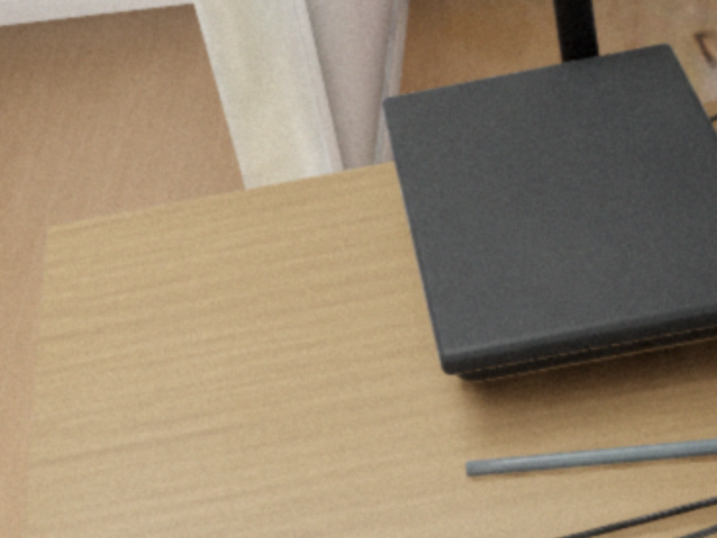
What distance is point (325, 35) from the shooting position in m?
2.372

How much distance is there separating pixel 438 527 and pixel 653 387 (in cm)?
22.3

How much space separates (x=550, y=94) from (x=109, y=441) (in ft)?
1.740

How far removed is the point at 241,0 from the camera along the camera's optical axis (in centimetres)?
208.9

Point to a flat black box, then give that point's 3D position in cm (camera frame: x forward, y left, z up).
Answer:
[574,272], at (128.4, -17.8, -0.3)

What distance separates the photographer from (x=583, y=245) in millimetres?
1308

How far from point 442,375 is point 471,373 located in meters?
0.042

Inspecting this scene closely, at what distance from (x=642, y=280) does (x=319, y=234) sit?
1.199ft

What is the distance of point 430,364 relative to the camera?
4.437 feet

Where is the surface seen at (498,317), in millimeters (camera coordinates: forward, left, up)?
(1258, -113, -39)

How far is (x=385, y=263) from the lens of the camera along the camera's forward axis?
1462 mm

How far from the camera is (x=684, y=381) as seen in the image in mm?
1294

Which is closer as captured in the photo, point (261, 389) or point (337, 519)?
point (337, 519)

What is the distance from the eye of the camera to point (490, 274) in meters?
1.298

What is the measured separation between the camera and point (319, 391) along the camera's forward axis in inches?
53.05

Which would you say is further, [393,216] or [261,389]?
[393,216]

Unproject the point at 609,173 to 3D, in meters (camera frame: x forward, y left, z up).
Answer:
(1.374, -0.222, 0.085)

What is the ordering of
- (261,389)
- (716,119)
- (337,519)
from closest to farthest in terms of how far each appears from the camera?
(337,519) < (261,389) < (716,119)
